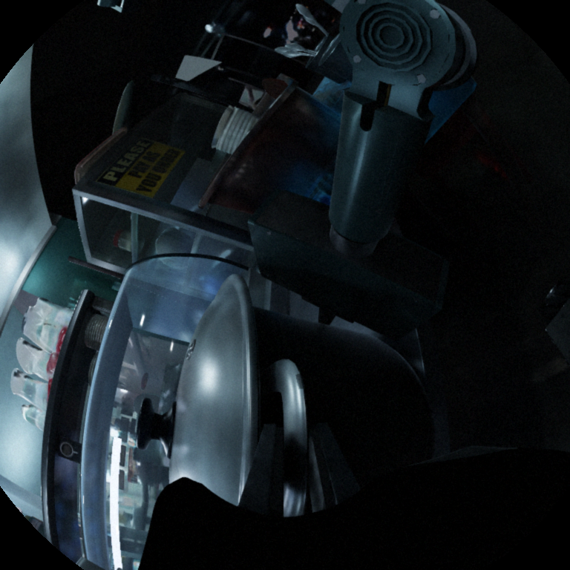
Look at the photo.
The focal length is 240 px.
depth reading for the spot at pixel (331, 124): 15.7 in
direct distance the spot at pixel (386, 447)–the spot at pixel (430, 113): 7.7 in
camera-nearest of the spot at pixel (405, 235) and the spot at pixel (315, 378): The spot at pixel (315, 378)
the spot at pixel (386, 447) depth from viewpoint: 5.2 in
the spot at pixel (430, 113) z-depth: 2.7 in
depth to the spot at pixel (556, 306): 15.3 in
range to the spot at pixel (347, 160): 3.8 in
